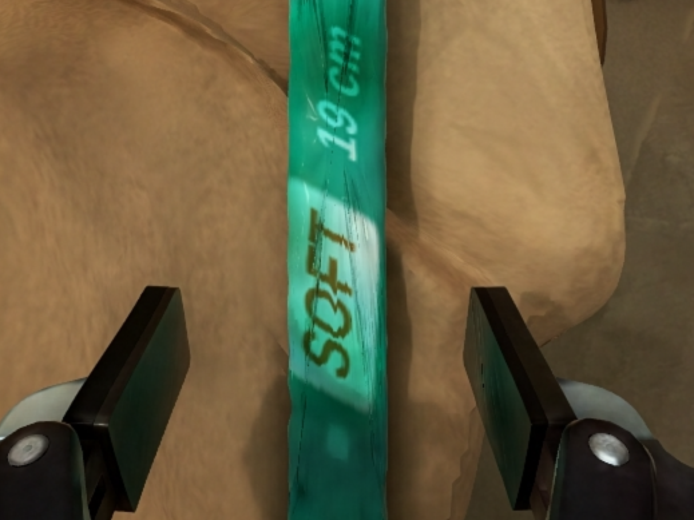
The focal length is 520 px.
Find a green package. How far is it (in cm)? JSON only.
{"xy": [356, 2], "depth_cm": 14.7}
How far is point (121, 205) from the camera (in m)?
0.169
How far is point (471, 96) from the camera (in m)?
0.174
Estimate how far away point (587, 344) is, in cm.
93.4
